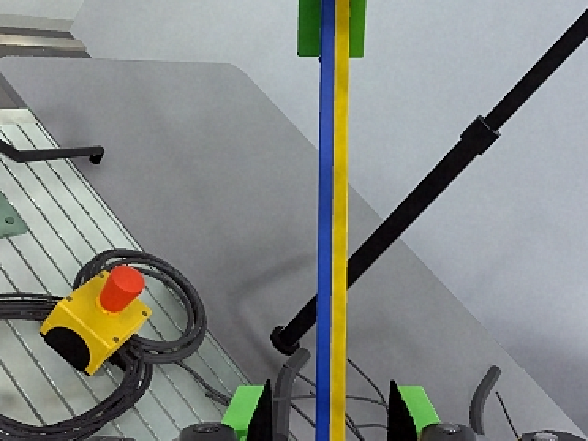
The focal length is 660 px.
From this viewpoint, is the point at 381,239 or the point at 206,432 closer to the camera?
the point at 206,432

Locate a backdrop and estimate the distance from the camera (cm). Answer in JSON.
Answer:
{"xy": [331, 247], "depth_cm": 17.9}

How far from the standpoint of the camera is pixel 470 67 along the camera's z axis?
6.013ft

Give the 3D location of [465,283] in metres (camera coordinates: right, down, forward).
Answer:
(0.519, 0.190, 1.966)

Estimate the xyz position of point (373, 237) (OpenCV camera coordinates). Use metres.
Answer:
(0.097, 0.021, 0.792)

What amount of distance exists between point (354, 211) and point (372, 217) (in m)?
0.047

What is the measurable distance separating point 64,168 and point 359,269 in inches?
16.44

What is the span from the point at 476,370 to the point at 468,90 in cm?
96.6

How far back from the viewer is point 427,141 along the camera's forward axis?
194.2cm

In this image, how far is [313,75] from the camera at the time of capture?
2.101 m

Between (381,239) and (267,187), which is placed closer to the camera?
(381,239)

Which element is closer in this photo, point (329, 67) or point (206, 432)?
point (206, 432)

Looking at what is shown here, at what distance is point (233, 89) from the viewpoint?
1.357 meters

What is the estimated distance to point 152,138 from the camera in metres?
1.060

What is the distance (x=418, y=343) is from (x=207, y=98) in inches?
23.61

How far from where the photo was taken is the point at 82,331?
667 millimetres

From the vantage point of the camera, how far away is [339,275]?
17.9cm

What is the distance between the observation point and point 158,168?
3.324 ft
